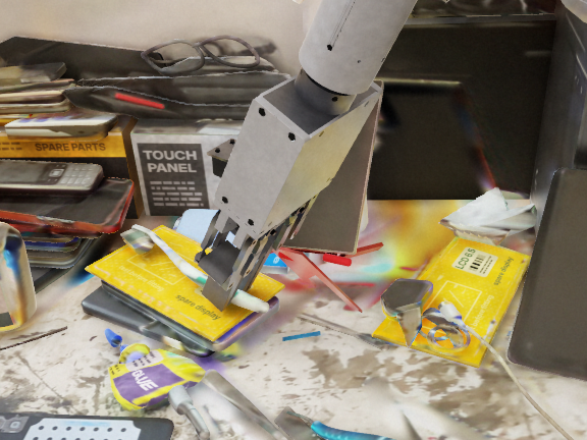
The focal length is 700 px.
Question: Estimate, in the real 3D scene, the distance from the spot at x=148, y=108 to the spot at x=197, y=68. Report lengths in cm.
Answer: 6.5 centimeters

Question: So how far away from us is the keypad phone located at x=59, y=180 in this picture? Report lengths in cm.
Answer: 68.5 centimeters

Question: How much farther away does the spot at x=197, y=68 sit than the spot at x=324, y=239? Report lengths in cm.
Answer: 12.4 centimeters

Question: Say whether the toothbrush located at x=139, y=240 is located less than 30 centimeters from the camera that shot this.
Answer: no

Question: For this image, determine the depth of the black phone located at x=562, y=287. Report lengths in cm.
Answer: 52.9 centimeters

Question: Identify whichever of the spot at x=389, y=328 and the spot at x=25, y=77 lies farther from the camera.
Answer: the spot at x=25, y=77

